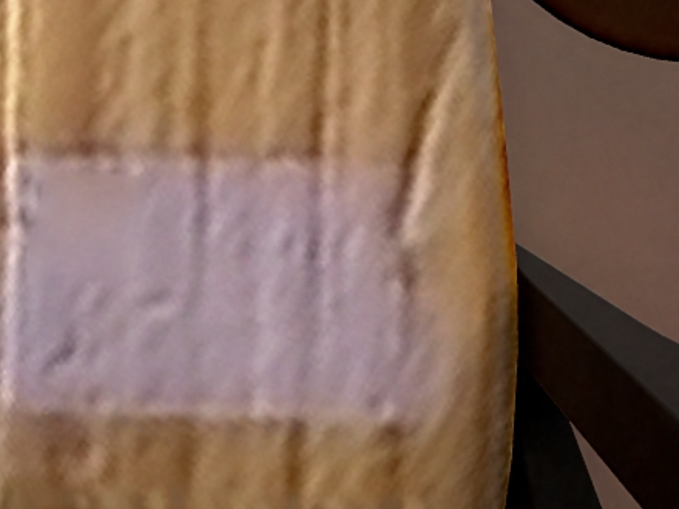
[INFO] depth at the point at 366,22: 9.1 centimetres
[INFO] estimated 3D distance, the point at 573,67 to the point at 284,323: 7.8 centimetres
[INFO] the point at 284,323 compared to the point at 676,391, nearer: The point at 676,391
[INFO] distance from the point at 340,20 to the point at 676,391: 4.6 centimetres
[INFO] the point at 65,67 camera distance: 8.9 centimetres
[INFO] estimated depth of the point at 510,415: 10.1 centimetres
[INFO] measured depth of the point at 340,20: 9.1 centimetres
